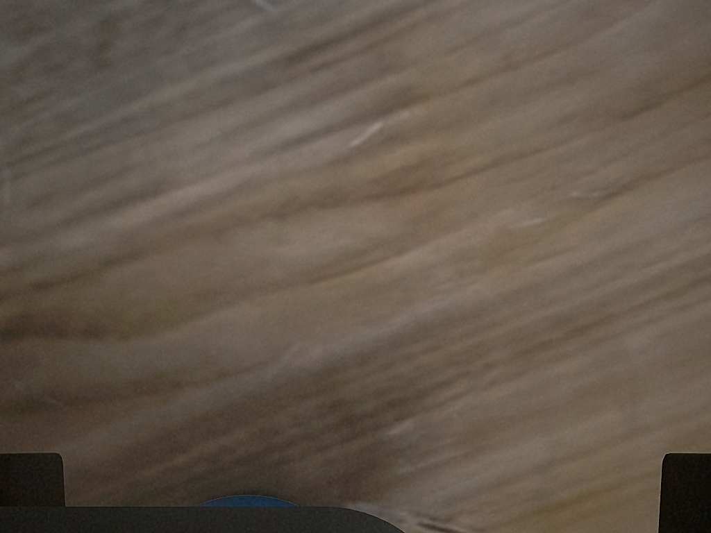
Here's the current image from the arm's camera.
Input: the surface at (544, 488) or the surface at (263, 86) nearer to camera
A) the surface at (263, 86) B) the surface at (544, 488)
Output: A)
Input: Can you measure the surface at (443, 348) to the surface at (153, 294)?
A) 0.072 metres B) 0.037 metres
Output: A)
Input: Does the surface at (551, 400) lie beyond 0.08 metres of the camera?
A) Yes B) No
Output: A)
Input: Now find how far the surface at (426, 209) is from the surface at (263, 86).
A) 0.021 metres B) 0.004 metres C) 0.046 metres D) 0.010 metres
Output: C)
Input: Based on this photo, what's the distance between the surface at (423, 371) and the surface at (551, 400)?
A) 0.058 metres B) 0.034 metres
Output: B)
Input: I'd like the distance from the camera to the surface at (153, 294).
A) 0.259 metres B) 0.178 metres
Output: B)
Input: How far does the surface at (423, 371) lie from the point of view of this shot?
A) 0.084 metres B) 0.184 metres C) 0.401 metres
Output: B)
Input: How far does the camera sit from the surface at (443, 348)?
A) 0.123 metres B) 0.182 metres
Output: B)
